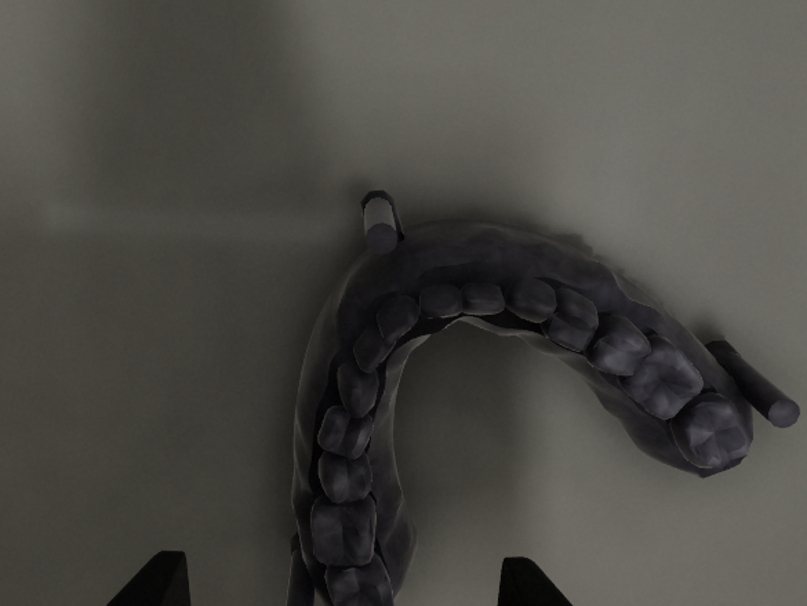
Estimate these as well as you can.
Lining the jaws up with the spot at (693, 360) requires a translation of 2 inches right and 0 inches up.
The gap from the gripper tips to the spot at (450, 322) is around 2 inches.
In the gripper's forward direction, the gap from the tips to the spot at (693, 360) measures 2 inches.
